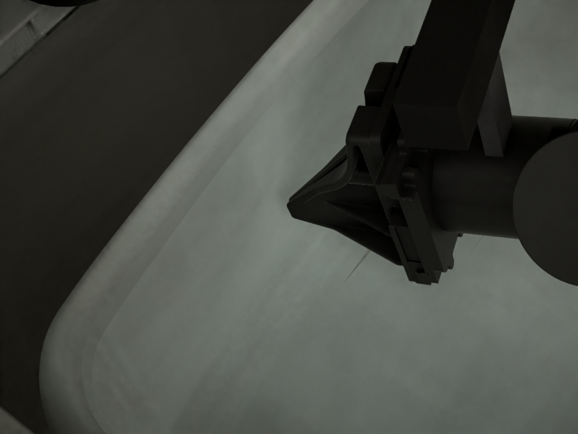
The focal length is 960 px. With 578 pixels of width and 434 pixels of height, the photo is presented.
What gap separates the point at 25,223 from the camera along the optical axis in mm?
522

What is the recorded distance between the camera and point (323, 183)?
489 mm

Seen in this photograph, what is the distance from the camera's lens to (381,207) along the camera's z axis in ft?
1.606

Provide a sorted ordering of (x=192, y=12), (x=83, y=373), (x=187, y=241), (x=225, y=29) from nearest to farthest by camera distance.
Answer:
1. (x=83, y=373)
2. (x=187, y=241)
3. (x=192, y=12)
4. (x=225, y=29)

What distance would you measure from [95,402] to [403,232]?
0.161 meters

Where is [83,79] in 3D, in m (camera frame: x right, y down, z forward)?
(-0.109, -0.073, 0.506)

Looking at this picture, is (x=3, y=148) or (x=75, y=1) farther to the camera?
(x=3, y=148)

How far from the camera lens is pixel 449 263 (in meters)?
0.470

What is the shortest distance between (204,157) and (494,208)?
0.136 metres

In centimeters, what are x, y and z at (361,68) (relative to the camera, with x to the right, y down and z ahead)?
(4.3, -8.8, 56.3)

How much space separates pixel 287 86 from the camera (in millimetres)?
495

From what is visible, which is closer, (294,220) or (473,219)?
(473,219)

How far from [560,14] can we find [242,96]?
204 mm

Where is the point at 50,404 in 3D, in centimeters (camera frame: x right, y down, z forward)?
(-9.8, 7.7, 39.3)

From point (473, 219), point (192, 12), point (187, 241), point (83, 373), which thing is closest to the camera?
point (83, 373)

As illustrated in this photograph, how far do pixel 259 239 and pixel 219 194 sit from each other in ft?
0.256

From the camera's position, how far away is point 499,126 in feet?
1.343

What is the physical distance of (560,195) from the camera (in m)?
0.345

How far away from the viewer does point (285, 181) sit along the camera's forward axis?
0.550 meters

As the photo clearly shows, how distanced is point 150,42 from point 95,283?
6.92 inches

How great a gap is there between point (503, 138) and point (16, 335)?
11.38 inches

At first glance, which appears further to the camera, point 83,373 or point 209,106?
point 209,106

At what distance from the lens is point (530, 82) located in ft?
1.974
